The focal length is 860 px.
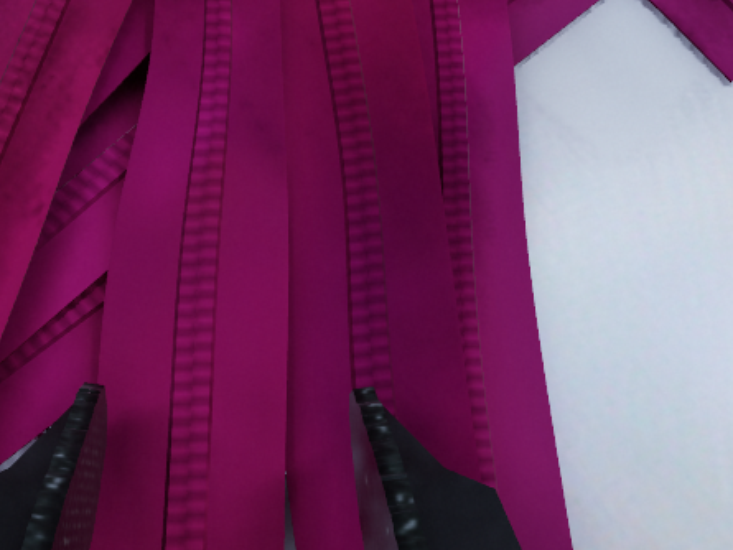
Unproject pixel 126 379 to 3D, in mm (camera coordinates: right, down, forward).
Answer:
(-42, 18, 143)

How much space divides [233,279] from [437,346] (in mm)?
38

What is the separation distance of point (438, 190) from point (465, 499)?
7.5cm

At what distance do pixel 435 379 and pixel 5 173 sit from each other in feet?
0.277

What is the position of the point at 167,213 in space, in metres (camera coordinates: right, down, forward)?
(-0.037, -0.011, 0.154)

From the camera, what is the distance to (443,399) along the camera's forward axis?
0.500 ft

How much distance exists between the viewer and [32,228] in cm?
14.3

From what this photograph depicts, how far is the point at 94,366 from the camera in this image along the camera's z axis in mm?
146

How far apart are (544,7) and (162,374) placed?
0.384 ft

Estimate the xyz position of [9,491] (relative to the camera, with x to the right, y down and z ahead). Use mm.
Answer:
(-43, 26, 98)

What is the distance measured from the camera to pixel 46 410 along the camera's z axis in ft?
0.462

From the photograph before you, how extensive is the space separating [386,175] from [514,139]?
0.097 ft

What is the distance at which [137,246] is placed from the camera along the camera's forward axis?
151 millimetres

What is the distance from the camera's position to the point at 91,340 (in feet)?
0.484

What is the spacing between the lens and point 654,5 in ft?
0.668

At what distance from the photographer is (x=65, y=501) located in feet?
0.312

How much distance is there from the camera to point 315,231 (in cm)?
16.0

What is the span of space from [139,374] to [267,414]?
0.023m
